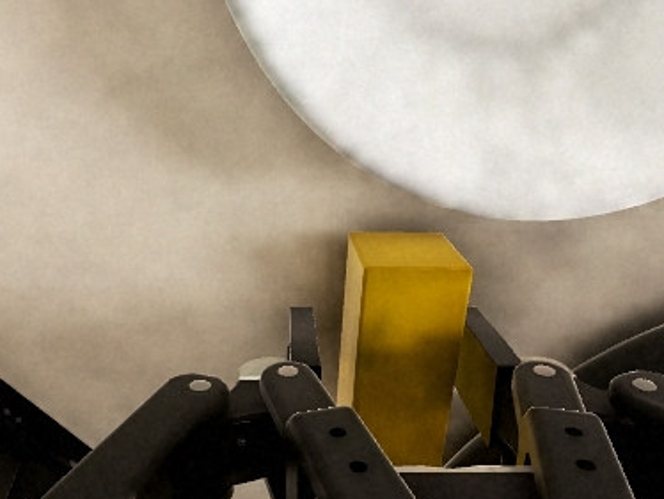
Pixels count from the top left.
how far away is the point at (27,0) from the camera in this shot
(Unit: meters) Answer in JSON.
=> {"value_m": 0.139}
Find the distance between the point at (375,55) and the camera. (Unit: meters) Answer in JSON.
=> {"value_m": 0.132}
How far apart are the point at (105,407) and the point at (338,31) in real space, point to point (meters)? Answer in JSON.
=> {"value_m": 0.132}
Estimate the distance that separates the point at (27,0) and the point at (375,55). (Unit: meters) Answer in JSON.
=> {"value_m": 0.084}
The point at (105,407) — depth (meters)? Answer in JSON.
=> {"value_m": 0.181}
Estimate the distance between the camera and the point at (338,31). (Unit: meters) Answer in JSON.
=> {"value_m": 0.126}
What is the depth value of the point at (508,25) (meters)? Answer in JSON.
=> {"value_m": 0.150}
